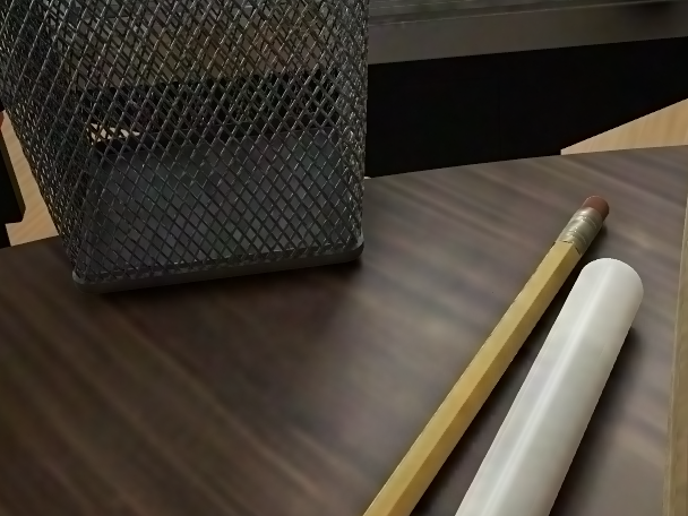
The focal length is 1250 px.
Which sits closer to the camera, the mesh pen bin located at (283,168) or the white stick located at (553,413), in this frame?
the white stick
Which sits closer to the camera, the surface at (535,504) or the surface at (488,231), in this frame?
the surface at (535,504)
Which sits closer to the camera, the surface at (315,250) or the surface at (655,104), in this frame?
the surface at (315,250)
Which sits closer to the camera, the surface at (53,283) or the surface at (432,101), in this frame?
the surface at (53,283)
